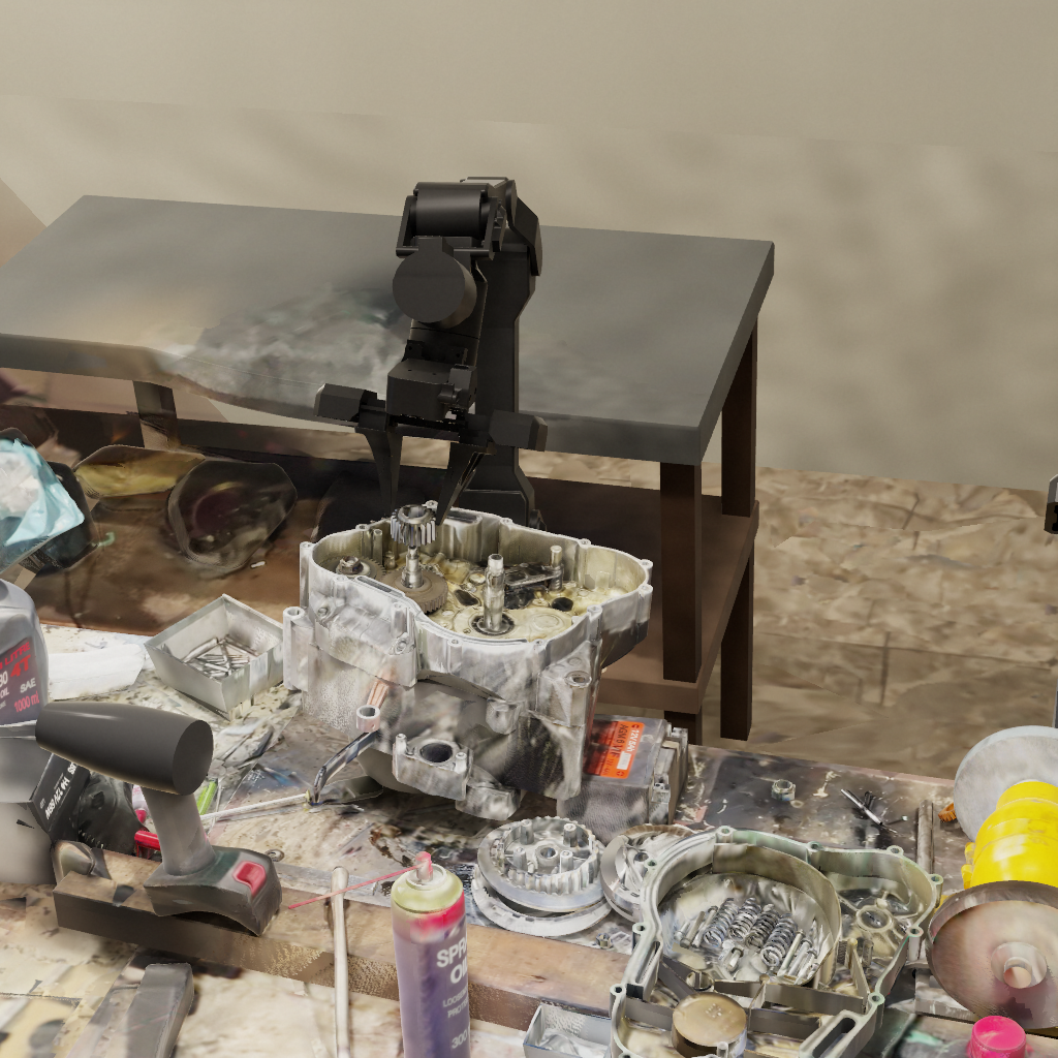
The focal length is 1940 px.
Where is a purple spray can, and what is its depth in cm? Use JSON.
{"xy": [441, 953], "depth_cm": 134.6}
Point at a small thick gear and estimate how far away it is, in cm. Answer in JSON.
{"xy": [415, 529], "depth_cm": 158.8}
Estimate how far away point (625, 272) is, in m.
2.742
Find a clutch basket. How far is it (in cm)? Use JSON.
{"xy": [543, 857], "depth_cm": 157.9}
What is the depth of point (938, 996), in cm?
144.2
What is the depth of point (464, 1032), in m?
1.390
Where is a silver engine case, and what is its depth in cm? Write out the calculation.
Location: (503, 730)
Edges: (283, 644), (601, 675)
Apparent span = sqrt((601 - 283)^2 + (675 - 644)^2) = 320 px
Actual span: about 27.5 cm
Distance = focal length * actual span / apparent span = 1940 * 27.5 / 320 = 166.7 cm
